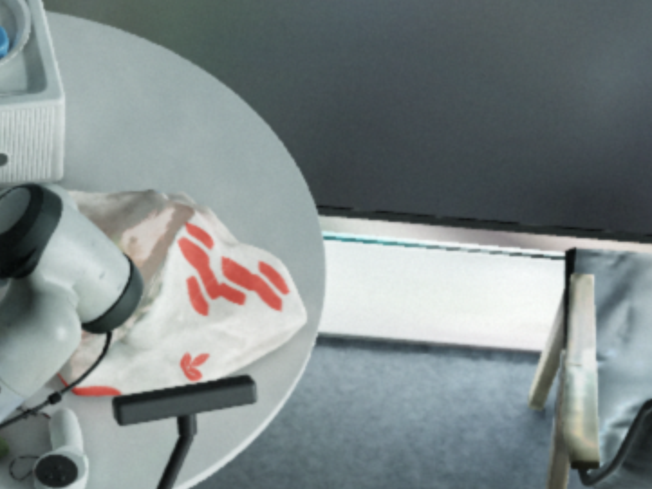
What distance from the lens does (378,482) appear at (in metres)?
5.28

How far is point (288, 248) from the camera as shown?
15.154 ft

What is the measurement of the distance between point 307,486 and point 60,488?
1.07 meters

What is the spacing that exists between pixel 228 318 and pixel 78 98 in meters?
0.56

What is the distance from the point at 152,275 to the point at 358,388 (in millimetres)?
958

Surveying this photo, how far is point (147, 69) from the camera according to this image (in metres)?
4.83

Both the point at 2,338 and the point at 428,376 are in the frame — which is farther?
the point at 428,376

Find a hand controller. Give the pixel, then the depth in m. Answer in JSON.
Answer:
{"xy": [64, 482], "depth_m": 4.247}

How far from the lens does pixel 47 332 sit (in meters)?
3.64

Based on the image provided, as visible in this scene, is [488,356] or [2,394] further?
[488,356]

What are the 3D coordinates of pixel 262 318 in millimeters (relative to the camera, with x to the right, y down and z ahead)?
(-89, 105, 4425)

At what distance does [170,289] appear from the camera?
429.9 cm

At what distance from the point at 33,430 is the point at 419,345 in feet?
4.18

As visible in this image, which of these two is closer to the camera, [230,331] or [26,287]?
[26,287]

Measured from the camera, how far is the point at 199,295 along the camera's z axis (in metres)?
4.37

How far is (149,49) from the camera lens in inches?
191.21

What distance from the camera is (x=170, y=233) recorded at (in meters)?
4.49

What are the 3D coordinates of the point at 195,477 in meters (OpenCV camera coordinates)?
(-0.180, 0.323, 4.327)
